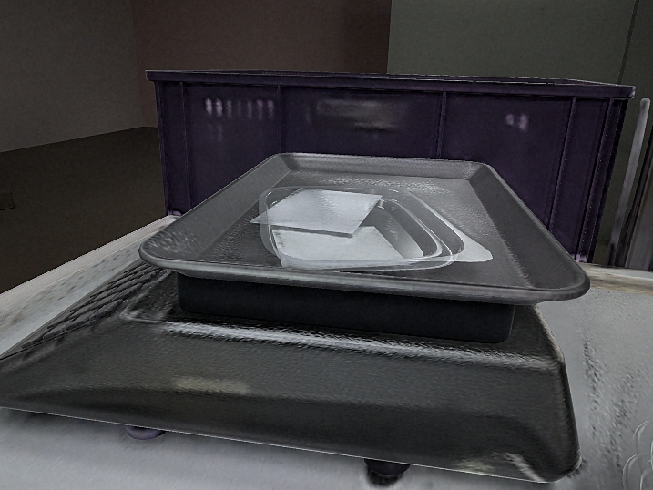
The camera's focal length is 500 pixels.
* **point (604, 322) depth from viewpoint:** 490 mm
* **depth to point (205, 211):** 345 mm
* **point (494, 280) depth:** 278 mm
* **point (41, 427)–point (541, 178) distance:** 539 mm
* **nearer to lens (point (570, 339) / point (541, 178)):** point (570, 339)
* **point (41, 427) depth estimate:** 328 mm
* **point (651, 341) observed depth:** 458 mm
